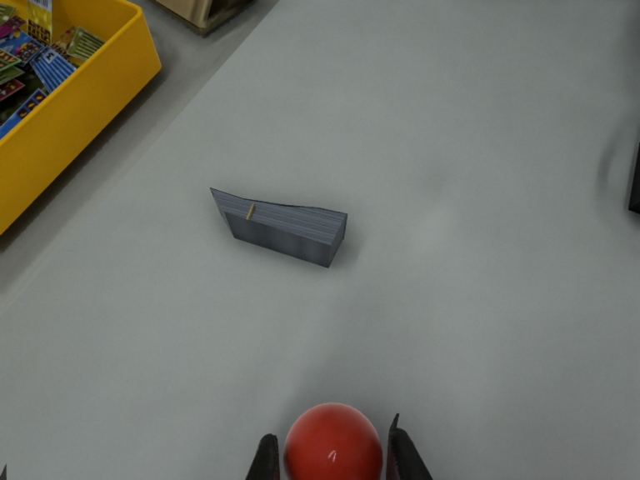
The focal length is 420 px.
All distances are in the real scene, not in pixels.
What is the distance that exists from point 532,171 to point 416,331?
10.4 cm

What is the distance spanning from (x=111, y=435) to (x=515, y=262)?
0.589 ft

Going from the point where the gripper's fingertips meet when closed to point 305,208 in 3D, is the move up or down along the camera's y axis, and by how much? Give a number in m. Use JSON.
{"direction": "up", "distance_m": 0.066}

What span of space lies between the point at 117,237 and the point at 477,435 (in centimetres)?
17.2

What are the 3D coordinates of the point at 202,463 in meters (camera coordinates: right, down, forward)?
(-0.043, 0.081, 0.151)

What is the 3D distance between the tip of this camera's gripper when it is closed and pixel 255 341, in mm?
70

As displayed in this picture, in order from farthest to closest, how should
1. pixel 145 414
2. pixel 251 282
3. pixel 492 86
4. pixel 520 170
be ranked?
pixel 492 86
pixel 520 170
pixel 251 282
pixel 145 414

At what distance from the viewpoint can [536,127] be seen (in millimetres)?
219

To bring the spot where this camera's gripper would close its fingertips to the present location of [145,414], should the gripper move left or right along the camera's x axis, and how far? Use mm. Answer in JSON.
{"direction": "left", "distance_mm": 70}

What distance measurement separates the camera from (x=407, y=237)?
7.53 inches

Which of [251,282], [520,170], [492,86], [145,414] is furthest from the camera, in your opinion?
[492,86]

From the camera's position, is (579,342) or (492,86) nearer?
(579,342)

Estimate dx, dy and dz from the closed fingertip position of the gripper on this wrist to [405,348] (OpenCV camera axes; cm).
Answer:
(3.1, -0.9, 6.1)

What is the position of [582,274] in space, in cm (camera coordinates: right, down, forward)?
(11.6, 1.5, 18.5)

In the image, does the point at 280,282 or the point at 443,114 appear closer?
the point at 280,282

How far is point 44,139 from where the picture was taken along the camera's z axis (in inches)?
6.96

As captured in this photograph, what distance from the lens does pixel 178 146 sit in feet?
0.69

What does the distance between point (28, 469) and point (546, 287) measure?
0.21m

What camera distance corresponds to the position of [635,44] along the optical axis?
9.73 inches

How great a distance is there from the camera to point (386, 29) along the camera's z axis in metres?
0.25

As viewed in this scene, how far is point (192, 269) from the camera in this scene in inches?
7.20

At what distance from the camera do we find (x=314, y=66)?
236 mm

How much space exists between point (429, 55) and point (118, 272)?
0.20 metres

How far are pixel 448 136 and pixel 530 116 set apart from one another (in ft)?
0.16

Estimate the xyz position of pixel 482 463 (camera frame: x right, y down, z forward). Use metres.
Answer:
(0.060, 0.082, 0.153)

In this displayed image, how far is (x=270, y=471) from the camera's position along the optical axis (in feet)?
0.30

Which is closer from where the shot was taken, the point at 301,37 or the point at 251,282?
the point at 251,282
